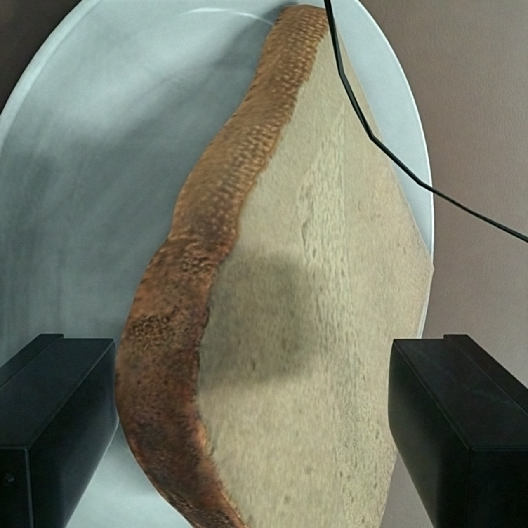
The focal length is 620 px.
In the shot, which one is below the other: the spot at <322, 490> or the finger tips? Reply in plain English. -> In the shot, the spot at <322, 490> is below the finger tips.
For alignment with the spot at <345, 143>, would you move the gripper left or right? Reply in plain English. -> Right, I think.
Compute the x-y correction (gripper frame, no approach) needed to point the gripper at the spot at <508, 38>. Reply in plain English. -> That's 13.3 cm right and 10.6 cm up.
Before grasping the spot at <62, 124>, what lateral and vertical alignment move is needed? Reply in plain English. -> Move 4.4 cm left and 5.1 cm up to align with the spot at <62, 124>.
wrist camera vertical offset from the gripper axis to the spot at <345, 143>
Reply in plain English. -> I'd say 4.8 cm up.
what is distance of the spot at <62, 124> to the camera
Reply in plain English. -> Around 14.1 cm.
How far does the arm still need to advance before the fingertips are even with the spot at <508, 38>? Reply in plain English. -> 22.1 cm from the fingertips.
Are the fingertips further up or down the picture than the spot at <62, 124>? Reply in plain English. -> The fingertips are further down in the picture.
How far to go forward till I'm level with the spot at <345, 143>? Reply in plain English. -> 5.4 cm forward.
